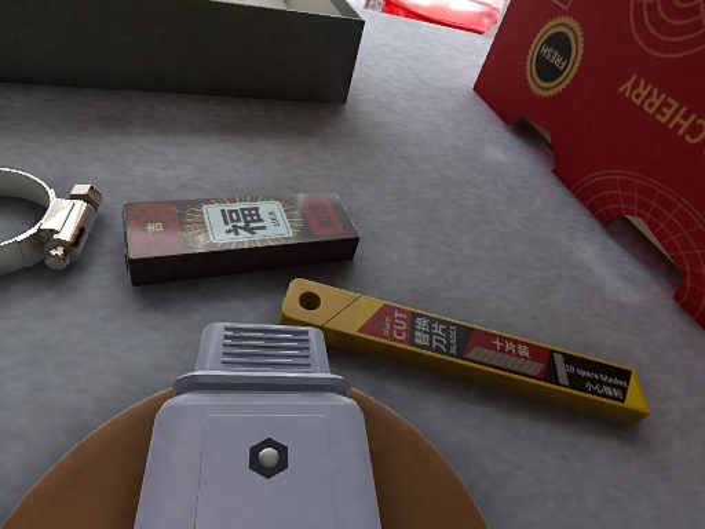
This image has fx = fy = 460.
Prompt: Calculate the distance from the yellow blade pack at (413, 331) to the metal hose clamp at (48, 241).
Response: 0.098 m

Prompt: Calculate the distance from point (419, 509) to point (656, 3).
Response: 0.202 m

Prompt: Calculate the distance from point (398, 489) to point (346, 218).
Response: 0.086 m

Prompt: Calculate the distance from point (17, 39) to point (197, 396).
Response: 0.174 m

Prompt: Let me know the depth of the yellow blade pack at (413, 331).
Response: 0.126 m

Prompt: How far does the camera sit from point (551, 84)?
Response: 0.226 m

